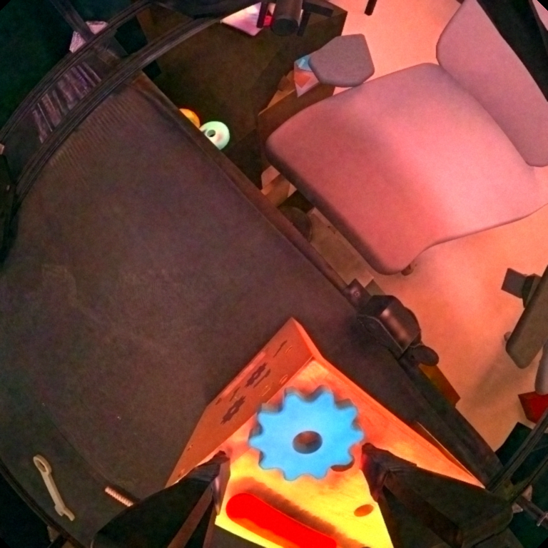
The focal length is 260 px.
Question: does the gripper need to shift left to line up with point (140, 94)
(yes/no)
Answer: yes

Question: Do I correct left or right to get aligned with point (134, 190)?
Answer: left

Question: In image terms, is point (238, 232) left of the end effector? (yes/no)
Answer: yes

Question: Guess how far point (238, 232) is from the lens. Measure in centimetres.
Answer: 24.0 cm

Question: Work out whether, in its camera frame, the gripper shifts up or down to point straight at point (140, 94).
Answer: up

Question: Tell me how much farther the gripper must advance to line up with point (134, 190). Measure in centimetres.
Answer: 15.6 cm

